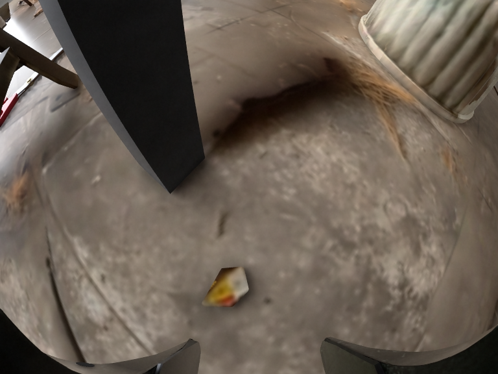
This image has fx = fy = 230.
- Quick one: is the point at (434, 31) leftward of the tool tip?
- no
- Find the left/right offset of the small yellow scrap at (231, 282) relative to the tips of the gripper. Report lengths in cm.
- 1.8 centimetres to the left
- need to line the fingers up with the point at (168, 83), which way, left or right?
- left
- L/R offset to the point at (447, 82) from the tips in cm?
- 26.7 centimetres to the right
- If the hand keeps moving straight where it points, how far until the fingertips are level with the small yellow scrap at (231, 282) in cm?
- 5.3 centimetres
- Along the approach direction, how far is the point at (434, 31) past the fingertips in cm?
- 13.9 centimetres
